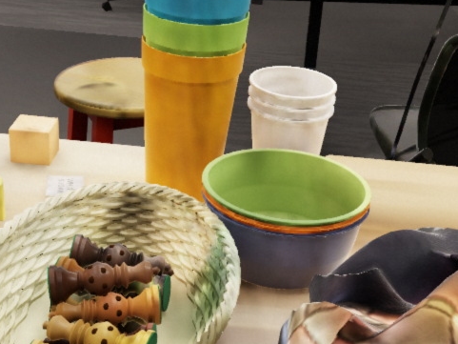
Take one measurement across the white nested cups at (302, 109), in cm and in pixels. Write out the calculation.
Physical size ≈ 7.9 cm
Edges: (247, 104), (333, 113)
Apparent size = √((333 − 247)² + (113 − 104)²) = 86 px
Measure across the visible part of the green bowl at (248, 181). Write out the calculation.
Physical size ≈ 13.5 cm
Edges: (201, 178), (371, 197)
Apparent size = √((371 − 201)² + (197 − 178)²) = 171 px
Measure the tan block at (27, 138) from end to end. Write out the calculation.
Physical size ≈ 5.0 cm
Edges: (9, 137), (59, 142)
Apparent size = √((59 − 9)² + (142 − 137)²) = 50 px
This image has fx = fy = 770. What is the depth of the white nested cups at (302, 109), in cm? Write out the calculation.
Depth = focal length × physical size ÷ apparent size = 770 × 7.9 ÷ 86 = 70.7 cm
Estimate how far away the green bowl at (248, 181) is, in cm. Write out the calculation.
Depth = focal length × physical size ÷ apparent size = 770 × 13.5 ÷ 171 = 60.8 cm
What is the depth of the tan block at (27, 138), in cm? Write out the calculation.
Depth = focal length × physical size ÷ apparent size = 770 × 5.0 ÷ 50 = 77.0 cm
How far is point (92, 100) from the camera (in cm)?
165.9
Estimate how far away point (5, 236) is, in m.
0.541
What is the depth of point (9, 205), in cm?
67.4
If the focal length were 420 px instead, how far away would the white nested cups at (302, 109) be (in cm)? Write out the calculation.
Depth = focal length × physical size ÷ apparent size = 420 × 7.9 ÷ 86 = 38.6 cm
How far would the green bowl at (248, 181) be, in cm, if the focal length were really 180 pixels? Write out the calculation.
Depth = focal length × physical size ÷ apparent size = 180 × 13.5 ÷ 171 = 14.2 cm
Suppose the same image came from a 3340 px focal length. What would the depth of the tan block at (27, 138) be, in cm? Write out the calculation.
Depth = focal length × physical size ÷ apparent size = 3340 × 5.0 ÷ 50 = 334.0 cm
